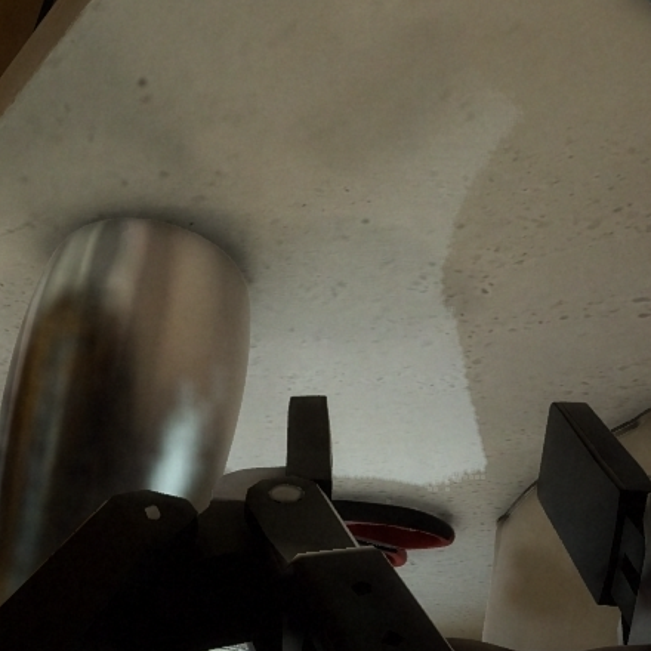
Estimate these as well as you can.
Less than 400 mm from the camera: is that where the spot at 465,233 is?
yep
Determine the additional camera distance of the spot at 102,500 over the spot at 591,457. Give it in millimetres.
about 113 mm
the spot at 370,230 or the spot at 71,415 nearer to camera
the spot at 71,415
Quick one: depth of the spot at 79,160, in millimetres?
about 297 mm
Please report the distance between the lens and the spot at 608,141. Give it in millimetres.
about 279 mm
